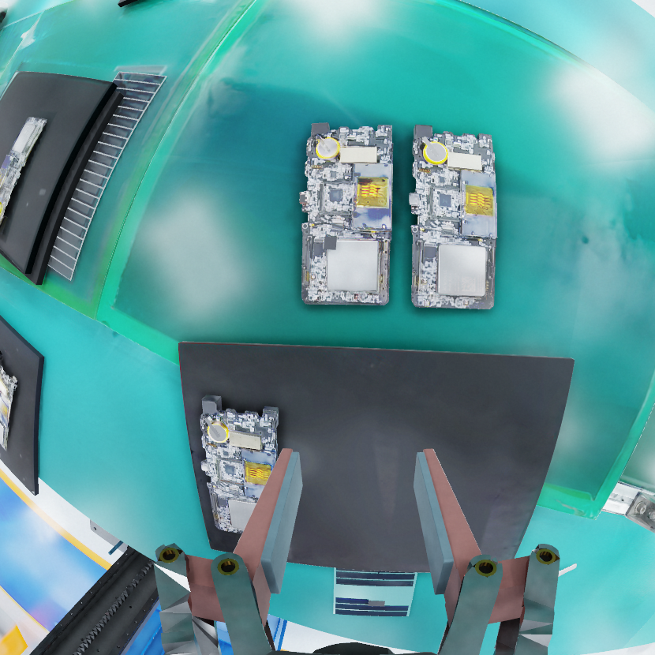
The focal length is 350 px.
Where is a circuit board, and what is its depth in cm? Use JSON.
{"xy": [340, 162], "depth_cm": 25.9}
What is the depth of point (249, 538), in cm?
9.0
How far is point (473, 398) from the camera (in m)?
0.271
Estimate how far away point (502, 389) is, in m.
0.267
